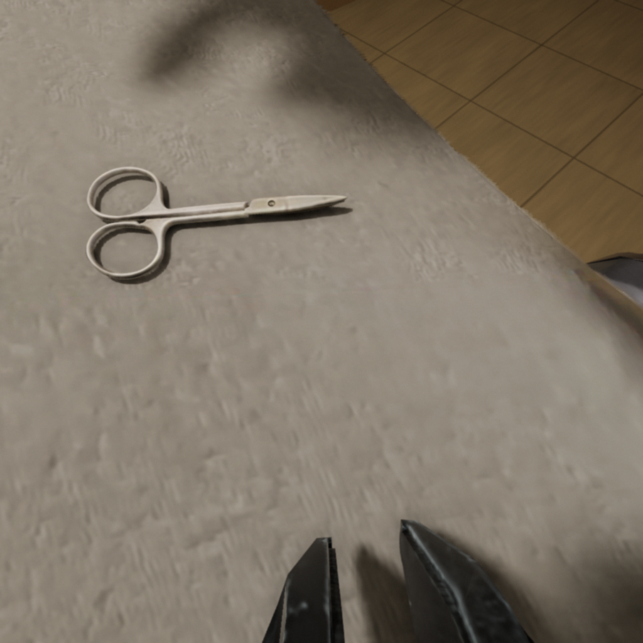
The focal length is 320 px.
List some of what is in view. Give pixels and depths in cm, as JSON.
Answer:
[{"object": "small silver scissors", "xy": [156, 209], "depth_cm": 10.4}]

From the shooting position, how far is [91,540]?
86 mm

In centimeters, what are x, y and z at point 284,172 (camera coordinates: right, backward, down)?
(-1.3, -11.2, -5.1)

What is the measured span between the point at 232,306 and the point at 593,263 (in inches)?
9.90

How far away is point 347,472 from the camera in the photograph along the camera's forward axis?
0.090 metres

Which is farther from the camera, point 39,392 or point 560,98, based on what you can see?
point 560,98

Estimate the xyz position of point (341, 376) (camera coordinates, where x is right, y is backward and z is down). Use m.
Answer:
(0.006, -0.094, 0.016)

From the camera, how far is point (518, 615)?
0.080m

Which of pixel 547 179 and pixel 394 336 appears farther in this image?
pixel 547 179

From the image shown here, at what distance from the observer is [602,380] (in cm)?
9.0

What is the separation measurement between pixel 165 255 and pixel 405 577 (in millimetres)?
105

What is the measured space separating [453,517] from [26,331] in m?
0.133

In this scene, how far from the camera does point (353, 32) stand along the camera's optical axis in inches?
57.58

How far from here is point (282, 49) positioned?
0.131 m

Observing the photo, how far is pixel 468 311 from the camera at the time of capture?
0.097 metres

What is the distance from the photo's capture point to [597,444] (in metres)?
0.086

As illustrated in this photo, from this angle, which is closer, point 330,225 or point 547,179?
point 330,225

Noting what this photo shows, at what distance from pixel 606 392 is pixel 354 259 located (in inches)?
3.13
